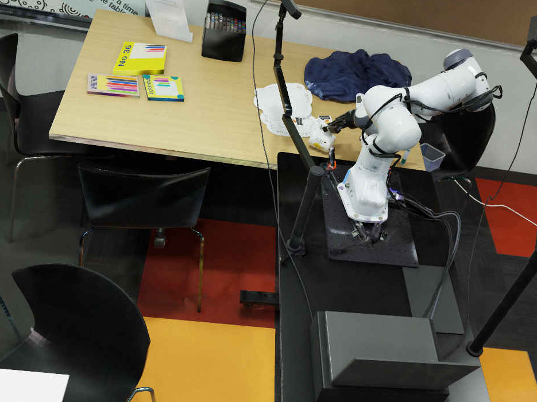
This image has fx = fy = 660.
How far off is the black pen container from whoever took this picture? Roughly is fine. 10 ft.
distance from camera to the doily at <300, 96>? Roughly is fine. 10 ft.
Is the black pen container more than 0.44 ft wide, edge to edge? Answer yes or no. Yes.
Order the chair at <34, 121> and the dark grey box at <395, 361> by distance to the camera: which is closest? The dark grey box.
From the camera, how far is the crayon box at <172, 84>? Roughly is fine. 9 ft.
